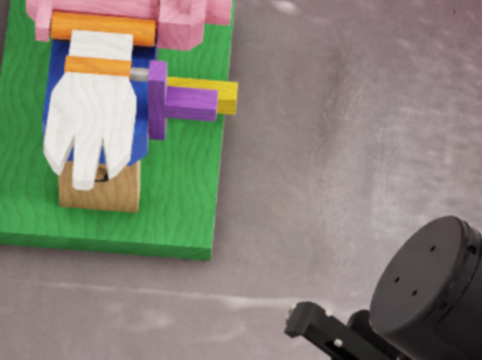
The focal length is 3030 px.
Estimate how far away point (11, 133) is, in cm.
172.4
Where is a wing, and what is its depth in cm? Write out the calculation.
Pixel: (102, 86)
Edges: (50, 99), (136, 106)
Apparent size = √((136 − 50)² + (106 − 99)²) = 86 px
Actual size ≈ 4.4 cm
Distance from the camera = focal length × actual size ÷ apparent size = 3030 × 4.4 ÷ 86 = 155.0 cm
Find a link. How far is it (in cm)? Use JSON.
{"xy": [189, 101], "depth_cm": 160.2}
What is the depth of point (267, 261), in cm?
171.2
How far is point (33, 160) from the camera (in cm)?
171.6
